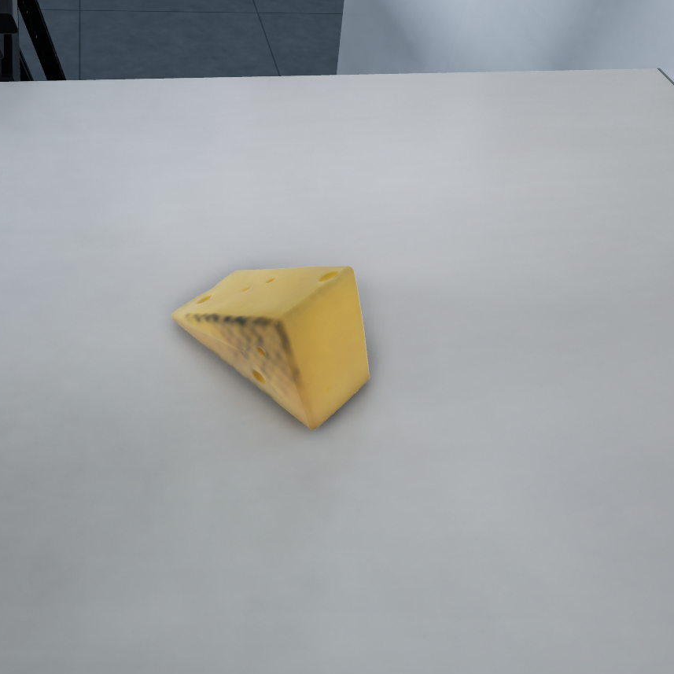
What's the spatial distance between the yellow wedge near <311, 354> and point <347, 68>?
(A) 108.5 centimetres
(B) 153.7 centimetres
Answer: (A)
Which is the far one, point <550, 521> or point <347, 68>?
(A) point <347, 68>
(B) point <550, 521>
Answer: (A)
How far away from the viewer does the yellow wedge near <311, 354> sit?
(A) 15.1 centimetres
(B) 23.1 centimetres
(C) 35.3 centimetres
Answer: (A)
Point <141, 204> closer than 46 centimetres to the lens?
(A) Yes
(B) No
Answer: (A)
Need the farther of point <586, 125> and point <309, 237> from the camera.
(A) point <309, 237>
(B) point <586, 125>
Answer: (B)
